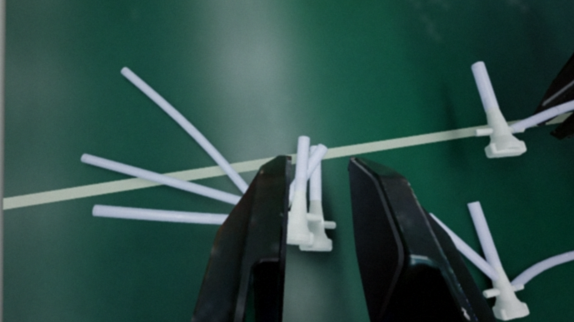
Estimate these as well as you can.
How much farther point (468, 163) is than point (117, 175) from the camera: 24 mm.
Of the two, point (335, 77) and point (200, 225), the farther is point (335, 77).
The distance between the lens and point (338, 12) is 162 mm.
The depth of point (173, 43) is 145 mm.
